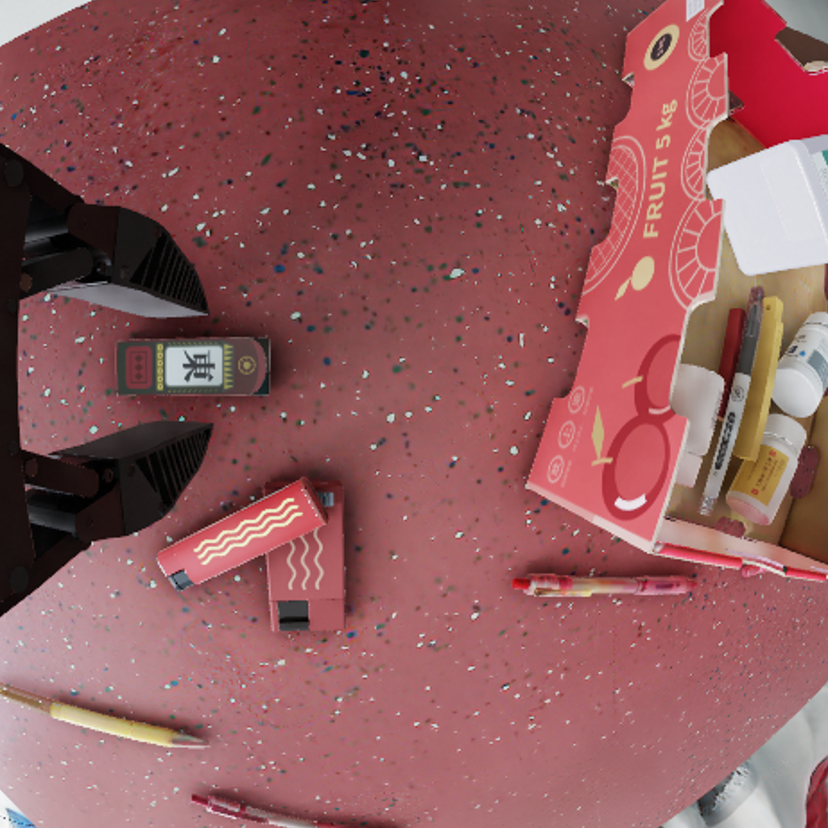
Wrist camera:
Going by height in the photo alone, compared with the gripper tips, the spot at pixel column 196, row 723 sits lower.
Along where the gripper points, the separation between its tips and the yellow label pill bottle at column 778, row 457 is 7 centimetres.
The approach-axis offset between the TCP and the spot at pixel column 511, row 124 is 6 centimetres.
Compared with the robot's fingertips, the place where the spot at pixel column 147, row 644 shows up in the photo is lower.
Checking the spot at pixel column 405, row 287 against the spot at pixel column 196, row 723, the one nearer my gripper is the spot at pixel column 405, row 287.
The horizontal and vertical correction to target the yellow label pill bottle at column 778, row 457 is 31 centimetres to the right and 5 centimetres down.
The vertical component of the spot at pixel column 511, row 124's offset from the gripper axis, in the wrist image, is 13 centimetres up.
